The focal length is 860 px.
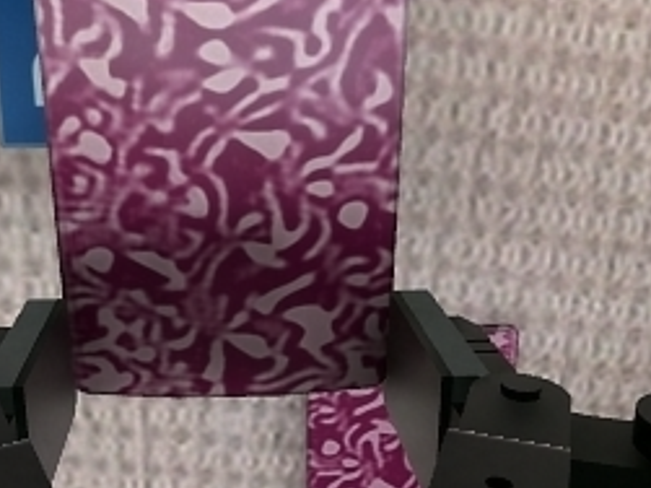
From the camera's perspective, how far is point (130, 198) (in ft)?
0.45

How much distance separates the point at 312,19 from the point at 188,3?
0.02m

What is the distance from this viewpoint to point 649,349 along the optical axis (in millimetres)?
252

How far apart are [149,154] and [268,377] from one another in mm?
45

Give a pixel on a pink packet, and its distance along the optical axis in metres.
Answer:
[216,3], 0.126 metres

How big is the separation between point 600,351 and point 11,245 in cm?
16.3

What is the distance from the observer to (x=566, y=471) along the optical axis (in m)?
0.09

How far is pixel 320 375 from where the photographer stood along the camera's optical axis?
0.15 m

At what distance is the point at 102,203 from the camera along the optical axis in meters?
0.14

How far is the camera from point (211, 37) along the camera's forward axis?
0.13m

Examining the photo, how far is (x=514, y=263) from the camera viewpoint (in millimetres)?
240

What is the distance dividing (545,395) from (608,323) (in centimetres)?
14.5

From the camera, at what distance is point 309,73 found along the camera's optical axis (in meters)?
0.13

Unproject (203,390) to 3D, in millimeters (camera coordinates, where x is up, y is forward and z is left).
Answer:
(-26, 150, 22)

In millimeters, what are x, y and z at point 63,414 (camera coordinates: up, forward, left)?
(-28, 139, 44)
